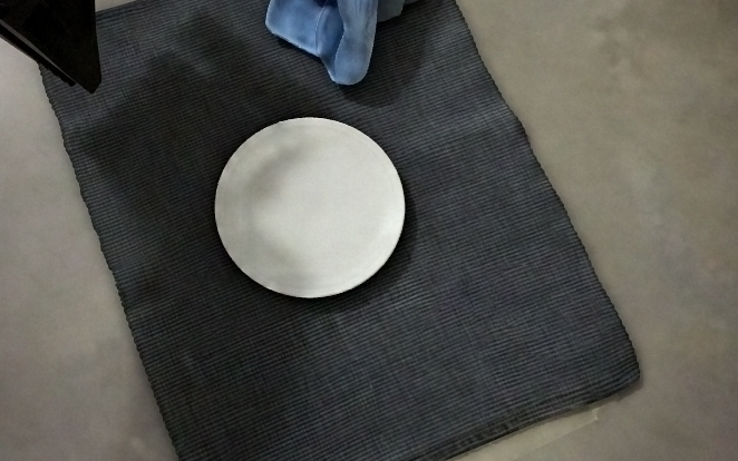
Given the spot at x=584, y=67 and the spot at x=17, y=327, the farther one from the lens is the spot at x=584, y=67.
The distance from the camera to the white plate near x=314, y=234 comes out to 59.9 cm.
The Euclidean distance from the spot at x=17, y=327 to the white plate near x=314, y=234 measures 22.2 cm.
